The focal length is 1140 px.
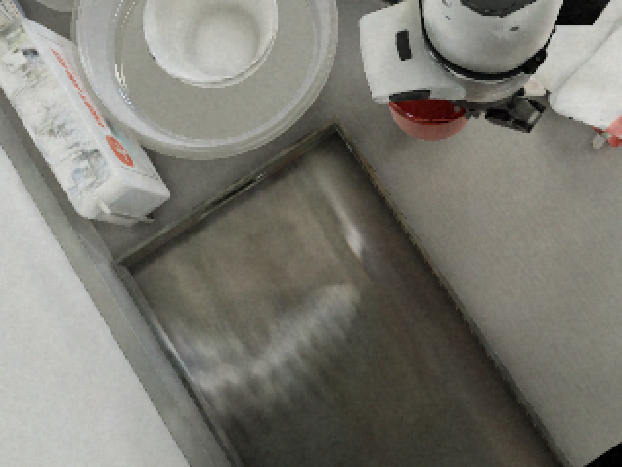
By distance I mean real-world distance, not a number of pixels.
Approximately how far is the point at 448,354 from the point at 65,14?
53.5 cm

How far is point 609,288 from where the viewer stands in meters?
1.084

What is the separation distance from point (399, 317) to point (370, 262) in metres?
0.060

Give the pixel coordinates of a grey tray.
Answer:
[245, 311]

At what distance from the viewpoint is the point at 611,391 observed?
1069mm

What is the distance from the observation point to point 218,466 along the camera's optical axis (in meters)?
1.015

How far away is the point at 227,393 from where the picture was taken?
1106 millimetres

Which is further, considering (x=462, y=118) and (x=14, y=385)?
(x=462, y=118)

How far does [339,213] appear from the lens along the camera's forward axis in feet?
3.677

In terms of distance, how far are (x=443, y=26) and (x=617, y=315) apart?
18.39 inches

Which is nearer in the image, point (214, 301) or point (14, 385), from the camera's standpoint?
point (14, 385)

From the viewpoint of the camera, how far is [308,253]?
1118 millimetres

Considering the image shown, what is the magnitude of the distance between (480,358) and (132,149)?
0.392 meters

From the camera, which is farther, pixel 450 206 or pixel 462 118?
pixel 450 206

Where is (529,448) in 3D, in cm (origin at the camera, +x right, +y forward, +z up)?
(20.2, 106.4, -19.9)

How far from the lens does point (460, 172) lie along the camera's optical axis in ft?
3.669

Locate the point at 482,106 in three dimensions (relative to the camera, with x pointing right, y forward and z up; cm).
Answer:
(13.0, 86.7, 9.7)

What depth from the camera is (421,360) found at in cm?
108.9
